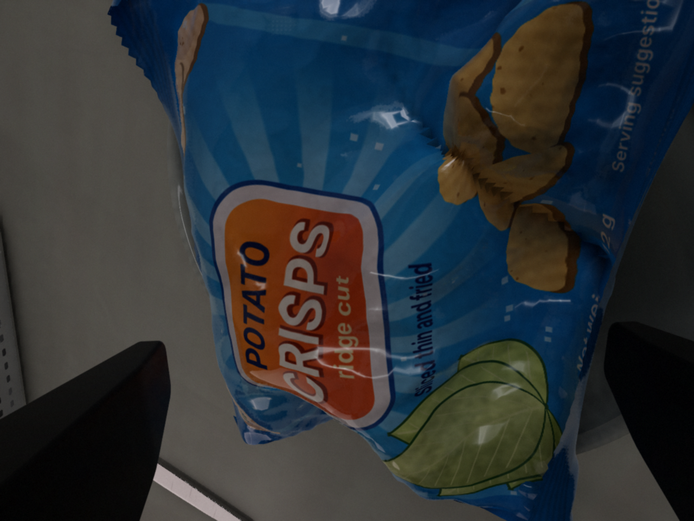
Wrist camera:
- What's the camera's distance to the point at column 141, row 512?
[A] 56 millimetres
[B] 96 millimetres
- [B] 96 millimetres
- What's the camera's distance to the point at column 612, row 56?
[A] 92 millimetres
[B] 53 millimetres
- [A] 92 millimetres
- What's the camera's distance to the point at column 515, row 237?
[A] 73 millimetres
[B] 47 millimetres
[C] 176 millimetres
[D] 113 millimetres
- [D] 113 millimetres
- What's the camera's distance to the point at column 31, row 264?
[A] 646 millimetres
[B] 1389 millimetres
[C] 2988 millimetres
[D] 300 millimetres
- [D] 300 millimetres
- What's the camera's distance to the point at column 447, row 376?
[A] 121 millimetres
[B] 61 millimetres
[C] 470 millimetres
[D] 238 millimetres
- [A] 121 millimetres
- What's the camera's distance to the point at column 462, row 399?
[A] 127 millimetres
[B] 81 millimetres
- [A] 127 millimetres
